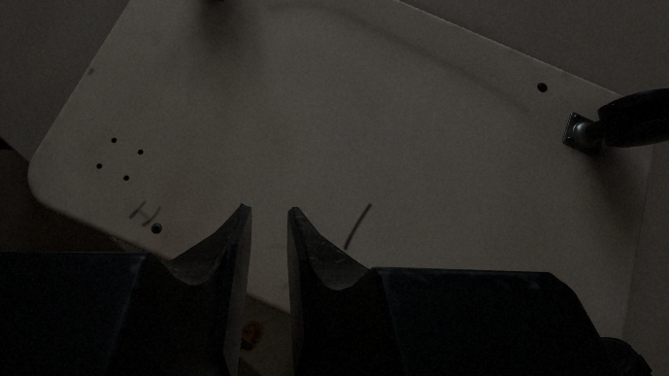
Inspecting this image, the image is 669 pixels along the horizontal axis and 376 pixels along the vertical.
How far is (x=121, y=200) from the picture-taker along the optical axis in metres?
0.233

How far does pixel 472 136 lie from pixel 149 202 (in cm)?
27.7

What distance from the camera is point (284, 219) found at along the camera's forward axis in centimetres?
26.5

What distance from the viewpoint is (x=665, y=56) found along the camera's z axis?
1.337 feet

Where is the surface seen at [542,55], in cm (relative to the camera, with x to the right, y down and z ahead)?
(19.8, -13.3, 38.6)

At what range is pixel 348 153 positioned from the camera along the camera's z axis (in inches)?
11.41

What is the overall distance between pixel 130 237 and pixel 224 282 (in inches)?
7.53

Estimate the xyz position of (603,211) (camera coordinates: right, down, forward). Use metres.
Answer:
(0.219, 0.019, 0.342)

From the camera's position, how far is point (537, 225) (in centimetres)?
32.2

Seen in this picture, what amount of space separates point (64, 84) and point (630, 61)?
1.885 ft

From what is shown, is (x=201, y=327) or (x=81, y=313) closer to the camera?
(x=81, y=313)

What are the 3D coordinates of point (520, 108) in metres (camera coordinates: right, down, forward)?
(0.158, -0.072, 0.342)

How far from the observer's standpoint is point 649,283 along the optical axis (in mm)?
417

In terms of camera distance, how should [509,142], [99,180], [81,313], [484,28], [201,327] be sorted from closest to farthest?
[81,313] < [201,327] < [99,180] < [509,142] < [484,28]

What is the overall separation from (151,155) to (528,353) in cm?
26.9

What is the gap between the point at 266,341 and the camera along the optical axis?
1.154 feet

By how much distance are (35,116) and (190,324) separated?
0.392 metres

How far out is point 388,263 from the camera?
28.1 cm

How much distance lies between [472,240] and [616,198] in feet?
0.457

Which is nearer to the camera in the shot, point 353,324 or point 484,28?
point 353,324

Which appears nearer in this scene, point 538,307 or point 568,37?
point 538,307

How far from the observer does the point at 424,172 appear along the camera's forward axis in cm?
30.5

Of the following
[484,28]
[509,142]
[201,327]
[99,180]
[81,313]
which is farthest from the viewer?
[484,28]
